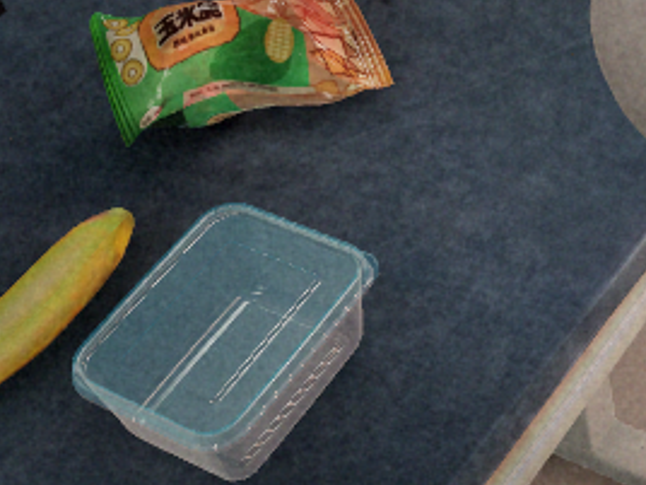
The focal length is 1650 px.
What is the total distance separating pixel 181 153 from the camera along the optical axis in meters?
1.027

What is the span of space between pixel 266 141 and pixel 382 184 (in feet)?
0.292

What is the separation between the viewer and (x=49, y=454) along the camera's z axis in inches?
34.78

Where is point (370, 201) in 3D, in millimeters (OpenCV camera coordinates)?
(28, -24, 961)

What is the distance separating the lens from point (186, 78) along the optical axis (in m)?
0.993

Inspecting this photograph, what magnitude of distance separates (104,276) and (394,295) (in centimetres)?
16.7

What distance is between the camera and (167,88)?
3.254ft

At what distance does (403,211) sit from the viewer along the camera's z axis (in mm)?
950

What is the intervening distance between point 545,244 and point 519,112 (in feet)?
0.366

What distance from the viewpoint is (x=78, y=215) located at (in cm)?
100.8

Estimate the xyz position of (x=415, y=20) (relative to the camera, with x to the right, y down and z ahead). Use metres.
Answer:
(0.060, -0.143, 1.066)

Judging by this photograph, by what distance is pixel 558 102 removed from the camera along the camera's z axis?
0.984 metres

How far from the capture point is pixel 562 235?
91.0cm

